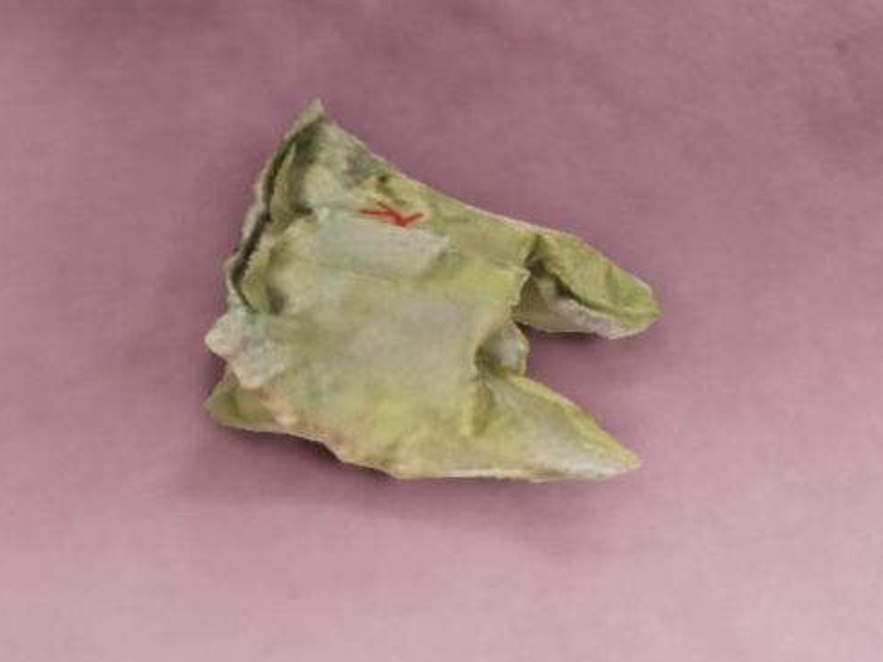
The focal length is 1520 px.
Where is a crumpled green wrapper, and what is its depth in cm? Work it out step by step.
Pixel: (407, 311)
Endpoints: (397, 478), (481, 210)
Size in pixels = sqrt((481 - 397)**2 + (478 - 210)**2) = 281 px
Actual size ~ 6.6 cm
Depth = focal length * actual size / size in pixels = 1520 * 6.6 / 281 = 35.7 cm
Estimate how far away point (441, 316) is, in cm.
33.7
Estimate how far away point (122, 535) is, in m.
0.336
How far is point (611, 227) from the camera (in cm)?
39.6
